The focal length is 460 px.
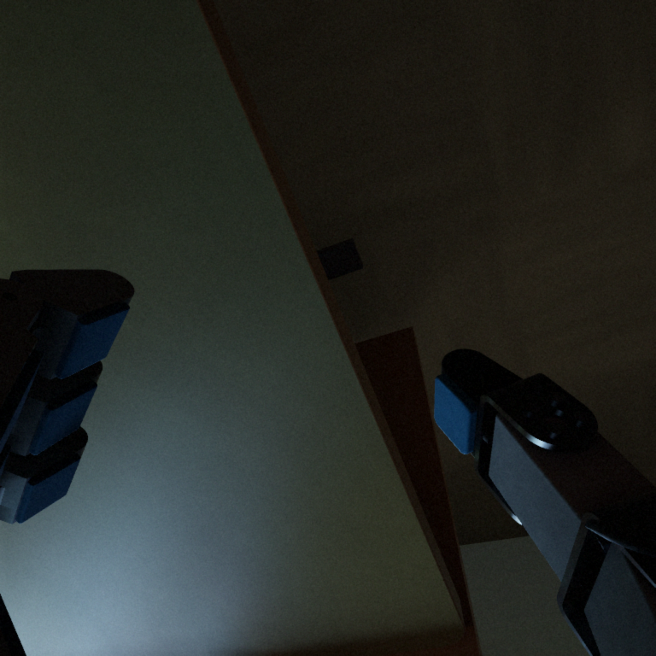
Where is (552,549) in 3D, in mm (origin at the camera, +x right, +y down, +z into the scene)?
(55, 54, 112)

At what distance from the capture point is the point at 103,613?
0.53m

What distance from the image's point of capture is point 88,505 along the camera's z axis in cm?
43.5

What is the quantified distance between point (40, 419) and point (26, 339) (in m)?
0.04

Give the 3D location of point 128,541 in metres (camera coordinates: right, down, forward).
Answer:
(-0.201, 0.214, 0.459)

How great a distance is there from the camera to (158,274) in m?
0.31

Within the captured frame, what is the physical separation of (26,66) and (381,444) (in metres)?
0.34

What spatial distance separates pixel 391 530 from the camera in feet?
1.40

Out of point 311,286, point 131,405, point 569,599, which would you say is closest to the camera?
point 569,599

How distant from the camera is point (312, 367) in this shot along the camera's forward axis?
0.34 m

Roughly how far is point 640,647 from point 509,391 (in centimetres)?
5.9

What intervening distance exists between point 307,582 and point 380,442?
0.692ft

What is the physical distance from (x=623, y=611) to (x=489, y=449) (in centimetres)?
5.4

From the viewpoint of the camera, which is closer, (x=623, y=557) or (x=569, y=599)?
(x=623, y=557)

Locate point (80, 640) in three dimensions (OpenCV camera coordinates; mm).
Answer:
(-306, 387, 565)

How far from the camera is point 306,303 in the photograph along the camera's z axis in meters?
0.31

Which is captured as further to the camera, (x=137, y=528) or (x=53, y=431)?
(x=137, y=528)

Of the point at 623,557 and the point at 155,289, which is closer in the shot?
the point at 623,557

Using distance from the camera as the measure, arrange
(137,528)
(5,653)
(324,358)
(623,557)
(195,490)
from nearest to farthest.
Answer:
(5,653) → (623,557) → (324,358) → (195,490) → (137,528)

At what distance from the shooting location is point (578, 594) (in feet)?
0.36

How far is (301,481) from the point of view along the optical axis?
401 millimetres

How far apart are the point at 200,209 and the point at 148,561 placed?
1.261ft

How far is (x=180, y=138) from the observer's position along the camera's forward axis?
0.27 meters
